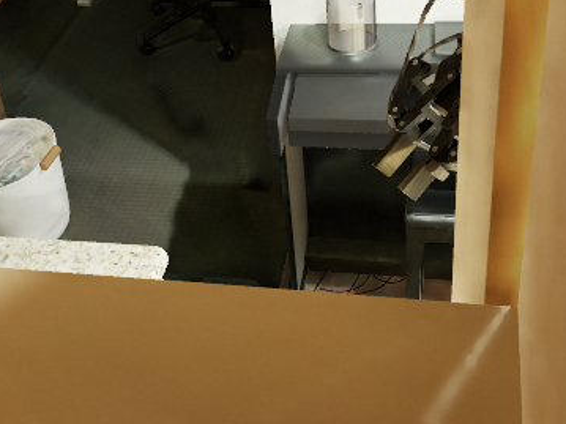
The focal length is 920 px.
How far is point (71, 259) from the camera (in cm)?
165.8
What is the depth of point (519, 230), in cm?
37.0
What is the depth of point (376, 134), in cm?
230.0
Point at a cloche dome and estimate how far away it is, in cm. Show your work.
Location: (358, 13)
Edges: (326, 16), (376, 16)
Apparent span = 376 - 326 = 50 px
Physical span: about 12.8 cm
Distance = focal length * physical span / apparent span = 920 * 12.8 / 50 = 235.5 cm
